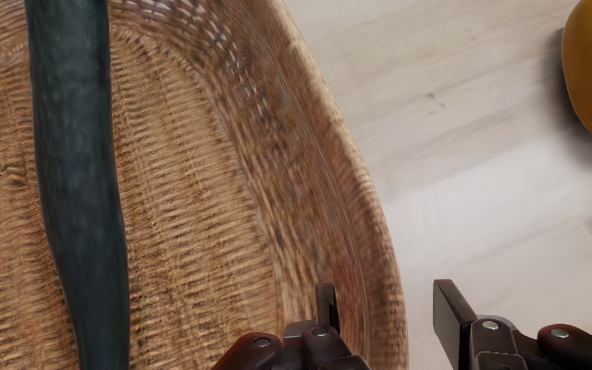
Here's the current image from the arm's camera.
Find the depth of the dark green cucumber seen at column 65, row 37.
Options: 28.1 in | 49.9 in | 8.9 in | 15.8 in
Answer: 8.9 in
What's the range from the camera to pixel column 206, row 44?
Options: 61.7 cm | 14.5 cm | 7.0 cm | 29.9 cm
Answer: 29.9 cm
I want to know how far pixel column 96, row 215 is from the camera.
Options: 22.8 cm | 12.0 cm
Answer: 22.8 cm
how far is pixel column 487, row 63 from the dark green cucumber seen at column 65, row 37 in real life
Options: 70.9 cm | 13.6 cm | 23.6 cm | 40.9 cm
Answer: 23.6 cm
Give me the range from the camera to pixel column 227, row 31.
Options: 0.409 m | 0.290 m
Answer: 0.290 m
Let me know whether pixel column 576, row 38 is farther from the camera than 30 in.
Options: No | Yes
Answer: No
